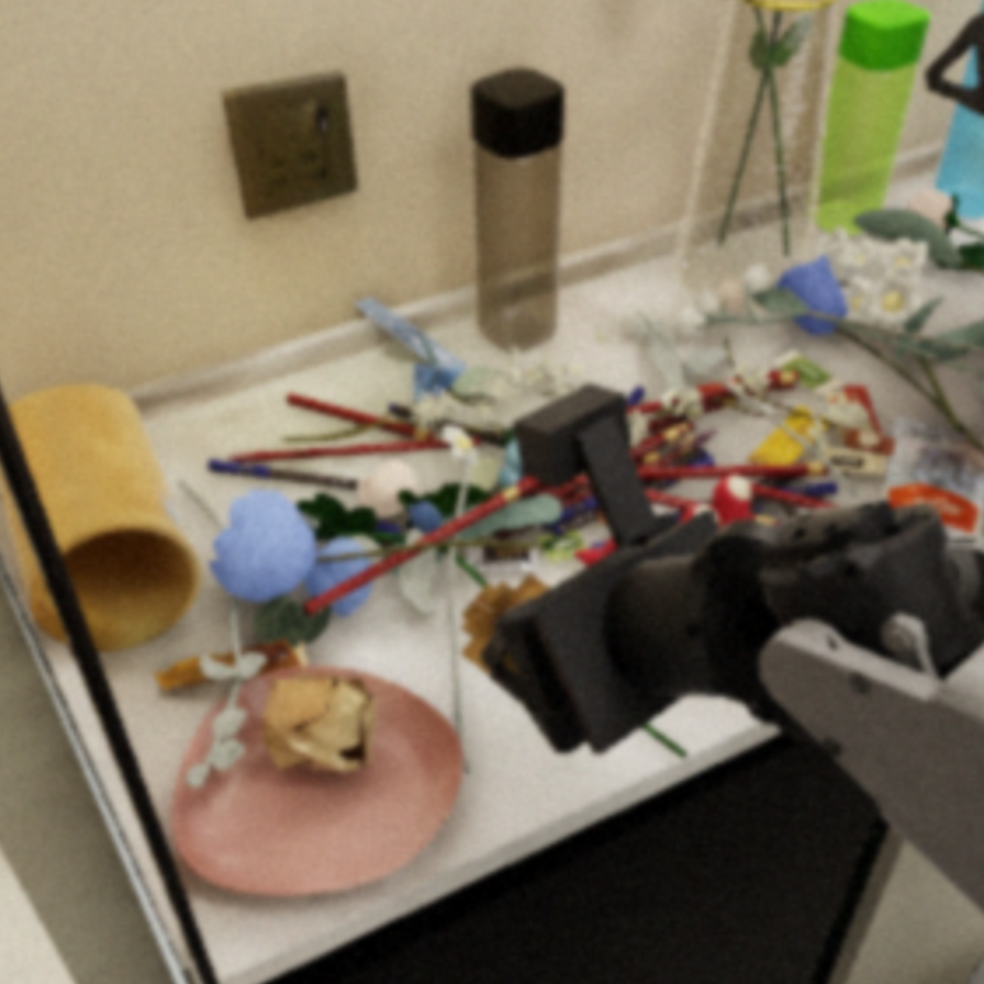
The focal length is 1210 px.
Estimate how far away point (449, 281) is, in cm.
100.4
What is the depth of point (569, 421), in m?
0.479
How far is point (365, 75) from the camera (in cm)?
85.1
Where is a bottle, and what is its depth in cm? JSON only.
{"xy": [520, 187], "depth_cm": 86.8}
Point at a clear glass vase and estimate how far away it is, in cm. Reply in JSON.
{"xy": [730, 208], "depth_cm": 95.3}
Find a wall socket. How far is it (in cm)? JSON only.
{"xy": [285, 148], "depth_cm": 84.5}
